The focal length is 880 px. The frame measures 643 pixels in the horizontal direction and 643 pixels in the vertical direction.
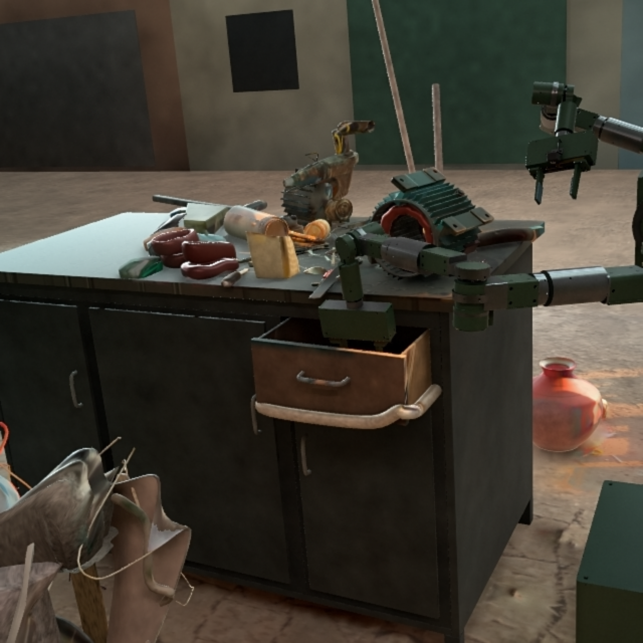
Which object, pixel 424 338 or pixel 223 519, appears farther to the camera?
pixel 223 519

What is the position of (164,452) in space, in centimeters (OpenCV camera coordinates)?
(-42.4, 35.4, 237.1)

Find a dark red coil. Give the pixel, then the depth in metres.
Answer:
(166, 245), 2.268 metres

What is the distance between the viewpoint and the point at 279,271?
2.11m

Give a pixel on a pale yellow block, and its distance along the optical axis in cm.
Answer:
(273, 262), 211.0 cm

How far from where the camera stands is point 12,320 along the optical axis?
2475 mm

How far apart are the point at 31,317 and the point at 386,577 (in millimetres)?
1188

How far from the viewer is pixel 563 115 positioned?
2068 millimetres

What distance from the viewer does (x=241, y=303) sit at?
2.12m

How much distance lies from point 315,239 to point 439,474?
75.5 centimetres

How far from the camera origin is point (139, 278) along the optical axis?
87.52 inches

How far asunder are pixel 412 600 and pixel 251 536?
45.7cm

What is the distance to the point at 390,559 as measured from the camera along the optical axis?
2.14 meters

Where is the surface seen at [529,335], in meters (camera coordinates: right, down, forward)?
(0.609, 0.040, 2.568)

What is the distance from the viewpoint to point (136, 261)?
7.270 feet

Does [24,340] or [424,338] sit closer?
[424,338]

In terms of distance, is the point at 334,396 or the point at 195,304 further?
the point at 195,304

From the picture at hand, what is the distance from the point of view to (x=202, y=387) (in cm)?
223.9

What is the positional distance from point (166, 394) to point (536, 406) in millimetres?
1489

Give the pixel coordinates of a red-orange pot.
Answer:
(579,402)
